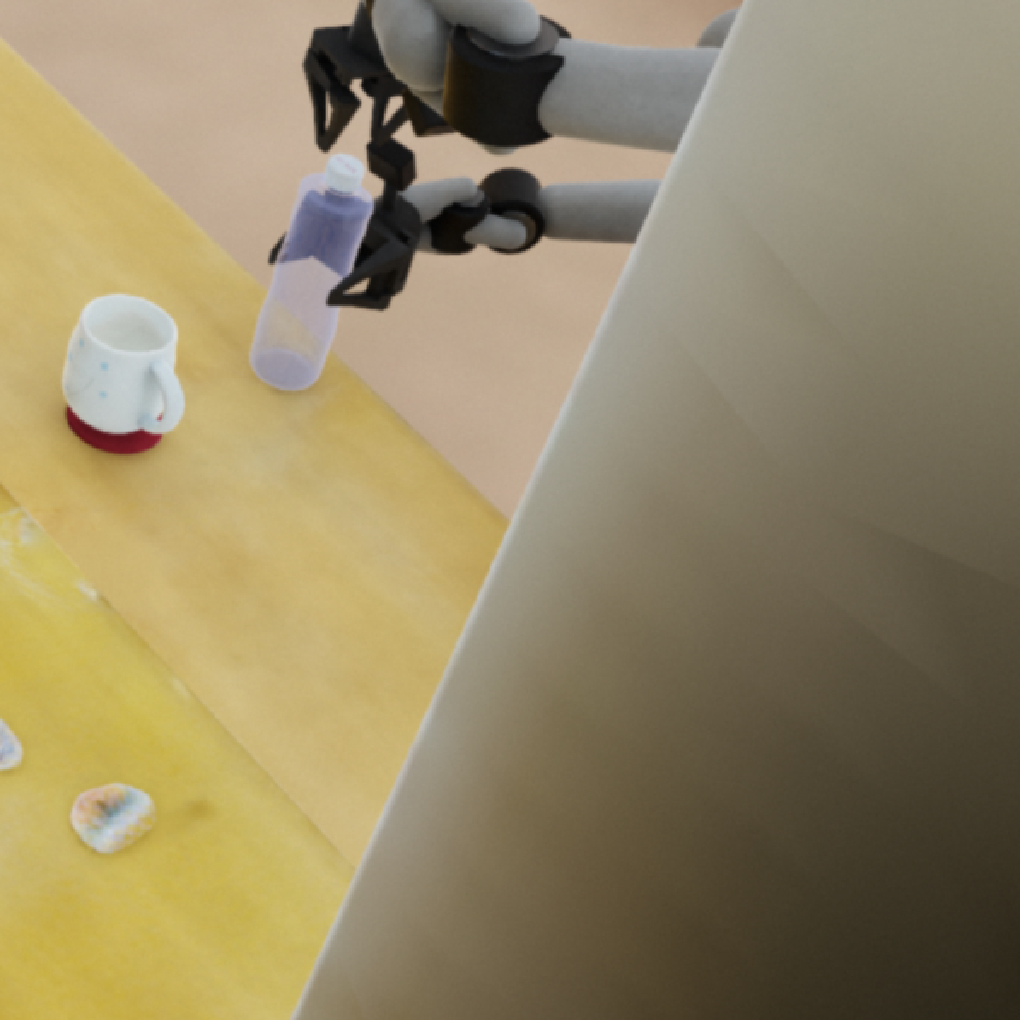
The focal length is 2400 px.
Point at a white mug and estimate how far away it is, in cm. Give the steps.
Position in the image: (122, 383)
Endpoints: (123, 294), (123, 433)
Size in the image = 433 - 294 = 139 px
Real size ~ 12.2 cm
Distance = focal length * real size / size in the image = 2400 * 12.2 / 139 = 210.6 cm
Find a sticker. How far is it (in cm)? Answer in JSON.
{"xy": [118, 814], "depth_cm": 176.2}
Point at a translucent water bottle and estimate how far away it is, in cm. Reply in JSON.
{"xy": [296, 308], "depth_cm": 216.6}
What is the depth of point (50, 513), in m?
2.05
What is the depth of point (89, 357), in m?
2.06
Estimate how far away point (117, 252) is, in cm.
232.4
